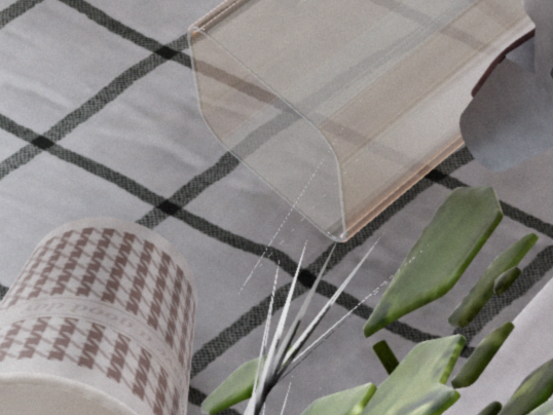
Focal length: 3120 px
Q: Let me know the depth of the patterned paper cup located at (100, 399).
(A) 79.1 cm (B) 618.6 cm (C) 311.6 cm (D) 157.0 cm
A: A
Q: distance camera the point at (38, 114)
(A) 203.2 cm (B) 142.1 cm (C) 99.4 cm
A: C
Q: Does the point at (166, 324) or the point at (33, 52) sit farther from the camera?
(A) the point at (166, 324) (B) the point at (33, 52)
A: B
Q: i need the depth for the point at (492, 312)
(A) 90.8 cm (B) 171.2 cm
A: A
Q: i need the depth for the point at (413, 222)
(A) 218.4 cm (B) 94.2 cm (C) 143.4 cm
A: B
